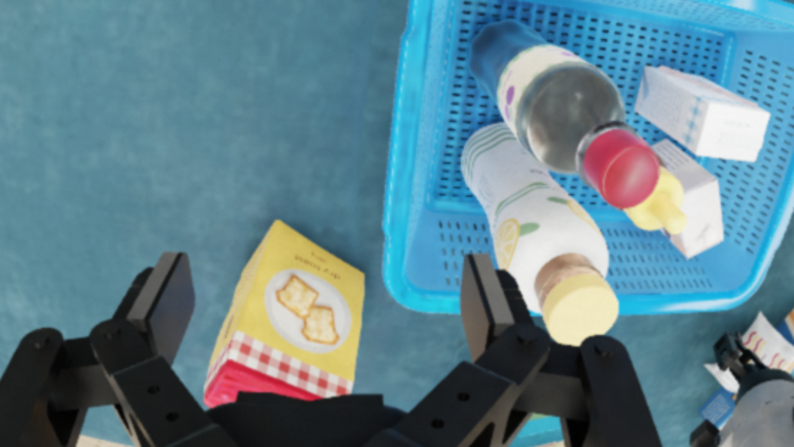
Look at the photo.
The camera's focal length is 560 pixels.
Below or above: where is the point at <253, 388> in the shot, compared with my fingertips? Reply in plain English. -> The point at <253, 388> appears below the fingertips in the shot.
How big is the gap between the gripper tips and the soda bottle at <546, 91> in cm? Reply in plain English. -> The straight-line distance between the gripper tips and the soda bottle at <546, 91> is 15.8 cm.
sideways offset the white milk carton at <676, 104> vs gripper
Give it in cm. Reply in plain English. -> The TCP must translate sideways to align with the white milk carton at <676, 104>, by 25.5 cm right.
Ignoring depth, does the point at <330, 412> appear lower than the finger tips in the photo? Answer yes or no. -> Yes.
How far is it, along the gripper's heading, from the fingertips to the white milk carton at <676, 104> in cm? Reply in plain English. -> The along-axis distance from the fingertips to the white milk carton at <676, 104> works out to 22.3 cm.
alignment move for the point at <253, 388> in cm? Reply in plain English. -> The alignment correction needed for the point at <253, 388> in the gripper's own frame is 6.6 cm left and 19.8 cm down.
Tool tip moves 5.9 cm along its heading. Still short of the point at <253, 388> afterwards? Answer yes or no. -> Yes.
